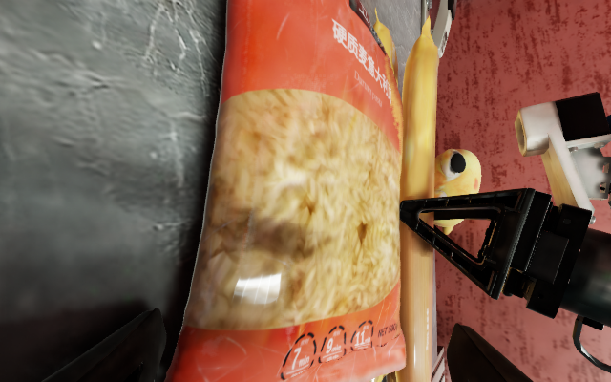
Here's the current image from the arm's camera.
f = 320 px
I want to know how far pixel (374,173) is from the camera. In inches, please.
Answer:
Looks like 7 inches.
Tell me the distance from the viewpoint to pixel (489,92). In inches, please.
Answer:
It's roughly 24 inches from the lens.
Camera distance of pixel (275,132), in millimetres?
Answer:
Pixel (275,132) sits about 113 millimetres away.
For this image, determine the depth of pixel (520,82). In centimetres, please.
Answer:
Roughly 59 centimetres from the viewpoint.
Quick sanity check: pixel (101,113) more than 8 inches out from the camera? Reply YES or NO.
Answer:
NO
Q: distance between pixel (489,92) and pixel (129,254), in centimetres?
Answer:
My estimate is 70 centimetres.
